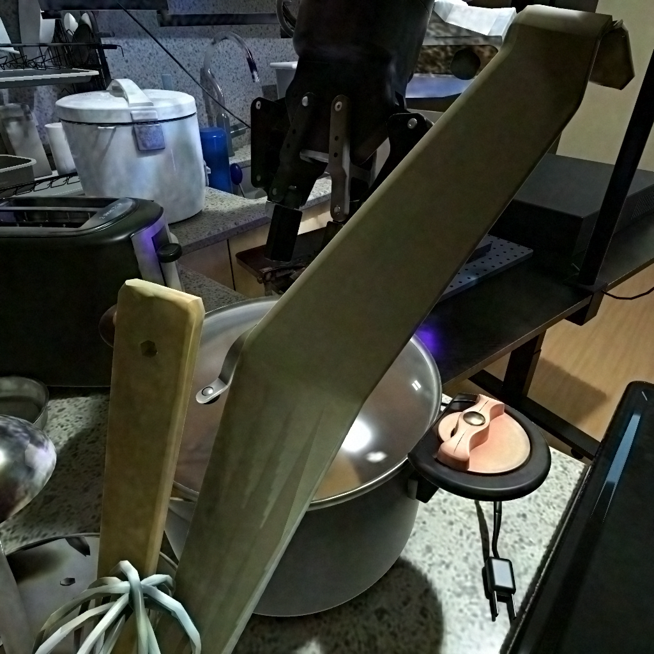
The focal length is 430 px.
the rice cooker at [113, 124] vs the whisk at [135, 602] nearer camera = The whisk.
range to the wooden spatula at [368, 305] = 12 cm.
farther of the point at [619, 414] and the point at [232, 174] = The point at [232, 174].
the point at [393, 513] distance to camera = 28 cm.
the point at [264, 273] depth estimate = 82 cm.
